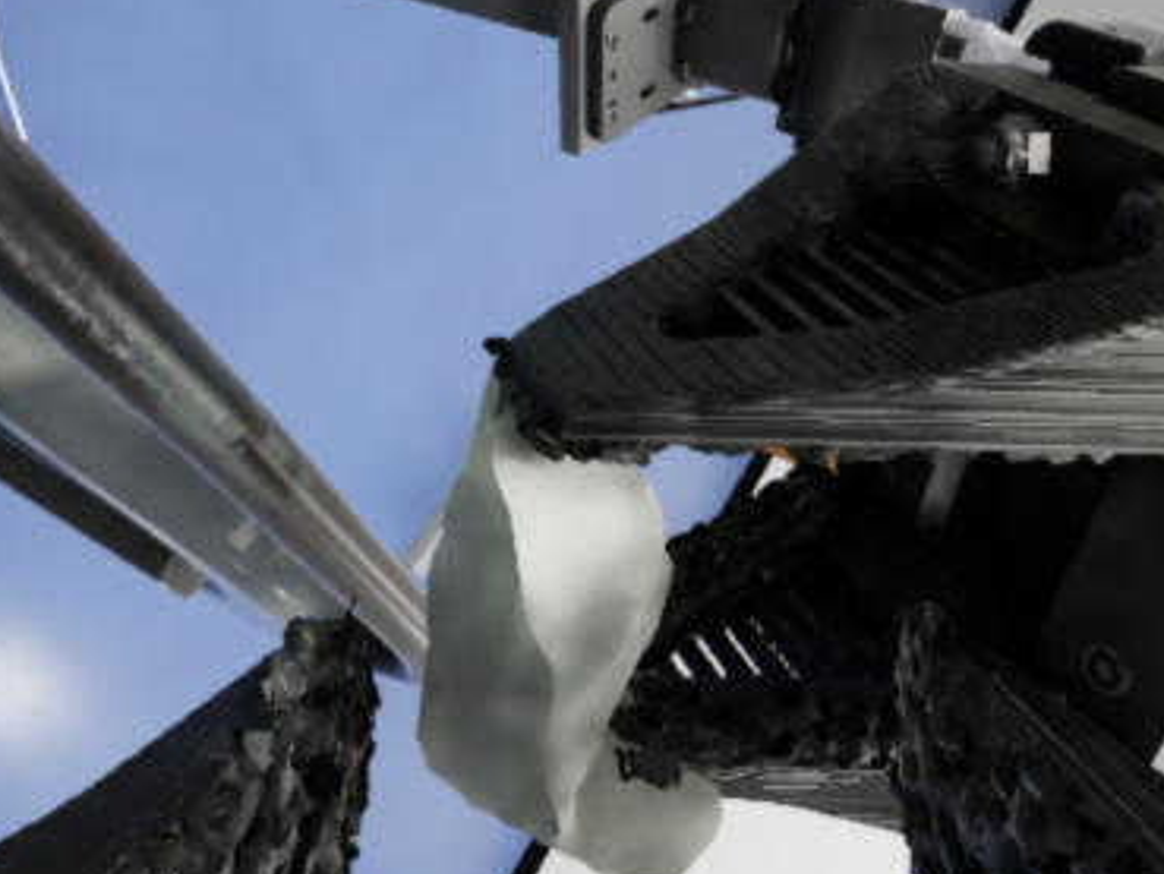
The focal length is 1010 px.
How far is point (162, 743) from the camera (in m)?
0.07
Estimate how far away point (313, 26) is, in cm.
167.4
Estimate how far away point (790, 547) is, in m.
0.15
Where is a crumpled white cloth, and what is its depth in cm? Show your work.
Pixel: (522, 711)
Edge pixels: (426, 660), (661, 613)
Size in pixels = sqrt((661 - 426)^2 + (660 - 613)^2) = 240 px
Real size ≈ 2.3 cm
Distance = focal length * real size / size in pixels = 1010 * 2.3 / 240 = 9.7 cm
